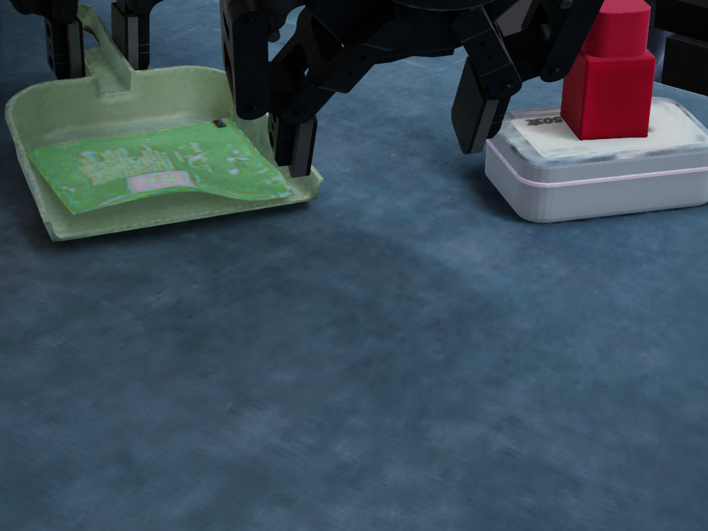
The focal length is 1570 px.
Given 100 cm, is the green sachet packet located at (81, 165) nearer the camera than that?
yes
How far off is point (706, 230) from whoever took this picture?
68.0 cm
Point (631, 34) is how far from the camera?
67.5 cm
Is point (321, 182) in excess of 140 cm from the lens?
no
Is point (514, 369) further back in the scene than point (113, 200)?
no
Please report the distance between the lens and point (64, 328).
59.4 cm
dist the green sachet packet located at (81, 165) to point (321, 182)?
10.9 cm
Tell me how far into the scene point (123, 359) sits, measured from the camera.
57.4 cm
